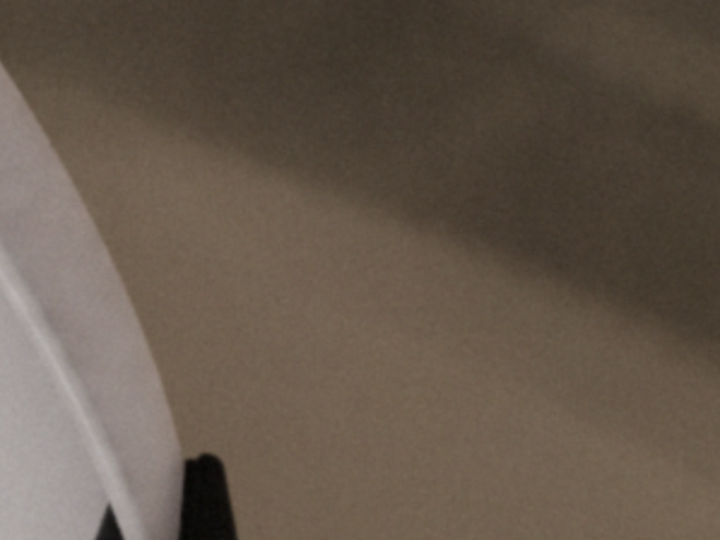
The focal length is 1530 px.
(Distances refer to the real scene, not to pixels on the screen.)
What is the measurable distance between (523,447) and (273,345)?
0.049m

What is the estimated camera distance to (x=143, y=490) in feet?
0.368

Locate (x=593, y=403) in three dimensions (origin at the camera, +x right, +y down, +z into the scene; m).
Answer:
(0.040, 0.023, 0.263)

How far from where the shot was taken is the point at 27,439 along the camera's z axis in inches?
5.35

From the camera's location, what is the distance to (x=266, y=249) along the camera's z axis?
0.269 meters

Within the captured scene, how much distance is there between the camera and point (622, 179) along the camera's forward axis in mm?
234

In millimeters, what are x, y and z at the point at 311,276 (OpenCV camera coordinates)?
(-8, 1, 269)

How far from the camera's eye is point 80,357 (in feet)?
0.346

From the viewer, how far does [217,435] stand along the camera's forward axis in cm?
30.4

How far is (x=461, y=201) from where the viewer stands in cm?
24.8

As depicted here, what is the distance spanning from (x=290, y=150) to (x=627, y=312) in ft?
0.200

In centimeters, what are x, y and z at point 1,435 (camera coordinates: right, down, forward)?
(-3.2, 1.5, 13.7)

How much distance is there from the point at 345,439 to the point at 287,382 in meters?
0.016

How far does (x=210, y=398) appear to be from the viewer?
11.73 inches

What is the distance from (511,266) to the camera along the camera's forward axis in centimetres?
25.2
